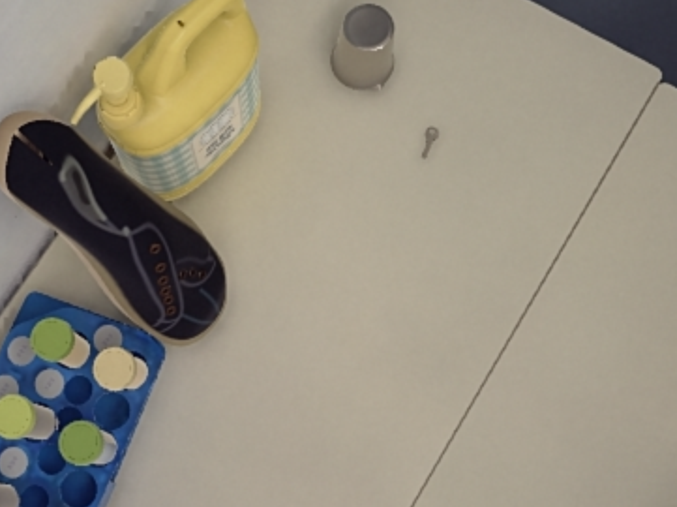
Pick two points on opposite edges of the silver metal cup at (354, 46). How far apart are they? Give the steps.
Actual size: about 5.6 cm
Opposite edges: (334, 46), (393, 48)
Size in the image = sqrt((393 - 334)^2 + (48 - 46)^2) = 59 px
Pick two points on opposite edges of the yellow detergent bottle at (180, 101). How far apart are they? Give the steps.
Actual size: about 16.1 cm
Opposite edges: (120, 163), (254, 28)
Size in the image = sqrt((254 - 120)^2 + (163 - 28)^2) = 190 px
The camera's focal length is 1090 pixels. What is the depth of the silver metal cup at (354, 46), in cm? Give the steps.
Distance = focal length * actual size / size in the image = 1090 * 5.6 / 59 = 103.5 cm
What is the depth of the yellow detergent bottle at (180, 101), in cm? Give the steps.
Distance = focal length * actual size / size in the image = 1090 * 16.1 / 190 = 92.4 cm
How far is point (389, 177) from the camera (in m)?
1.008
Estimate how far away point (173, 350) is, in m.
0.977
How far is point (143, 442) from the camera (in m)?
0.956
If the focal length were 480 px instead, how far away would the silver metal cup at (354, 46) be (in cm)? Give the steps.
Distance = focal length * actual size / size in the image = 480 * 5.6 / 59 = 45.6 cm
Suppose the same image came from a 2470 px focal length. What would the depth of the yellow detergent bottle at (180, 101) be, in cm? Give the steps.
Distance = focal length * actual size / size in the image = 2470 * 16.1 / 190 = 209.3 cm
